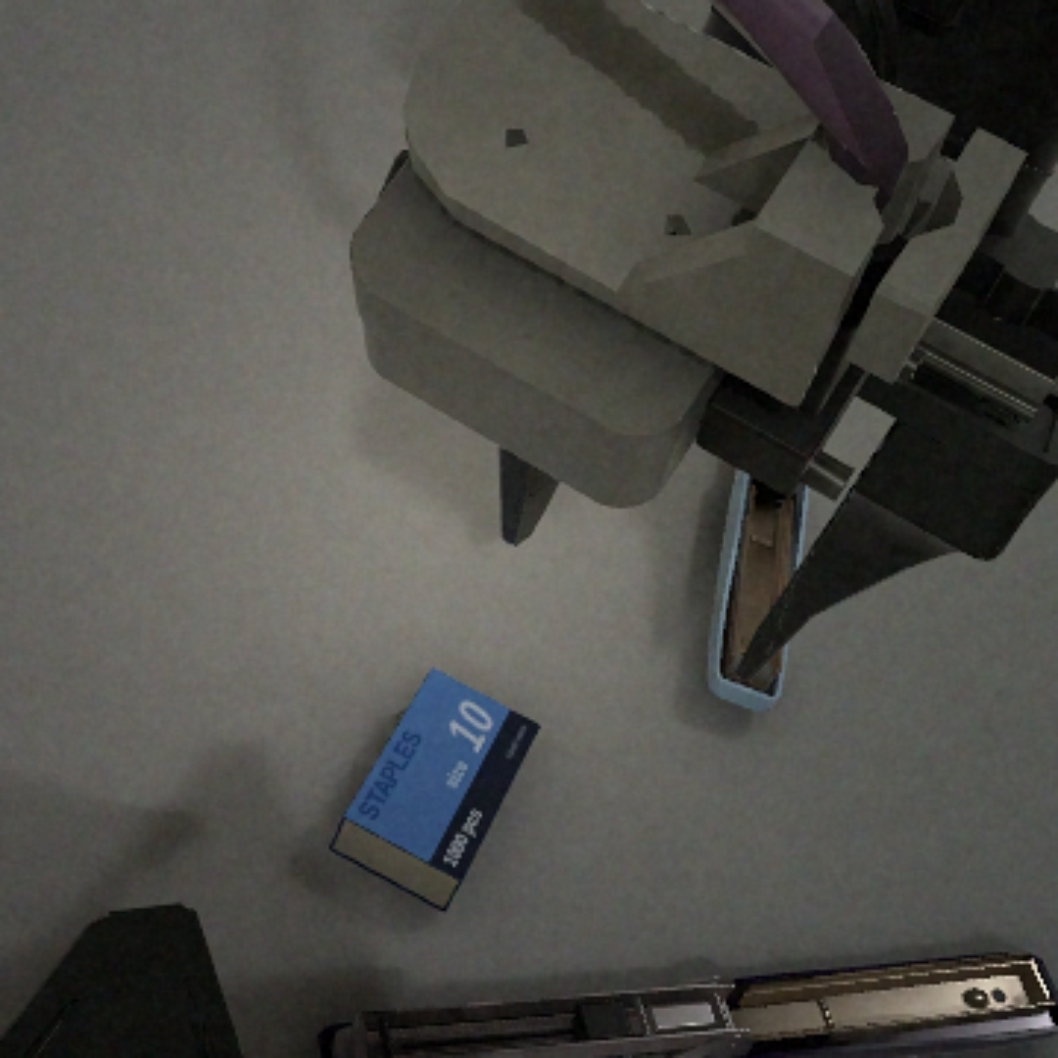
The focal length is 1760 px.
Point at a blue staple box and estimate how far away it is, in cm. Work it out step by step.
Location: (465, 780)
Opposite edges: (379, 758), (493, 819)
Size in the image = sqrt((493 - 379)^2 + (819 - 758)^2) = 129 px
Actual size: about 2.8 cm
Distance from the camera = focal length * actual size / size in the image = 1760 * 2.8 / 129 = 38.2 cm
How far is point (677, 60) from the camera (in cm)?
19.2
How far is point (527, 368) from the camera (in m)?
0.186
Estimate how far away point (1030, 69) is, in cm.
24.1
